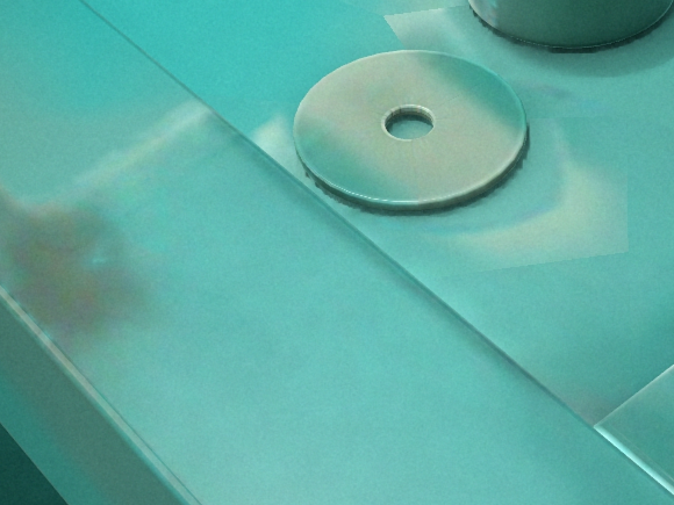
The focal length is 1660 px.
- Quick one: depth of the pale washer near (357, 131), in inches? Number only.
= 10.6
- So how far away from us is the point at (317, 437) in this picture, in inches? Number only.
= 8.7
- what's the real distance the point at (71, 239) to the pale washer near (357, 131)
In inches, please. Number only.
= 2.0
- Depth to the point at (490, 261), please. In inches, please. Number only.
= 9.8
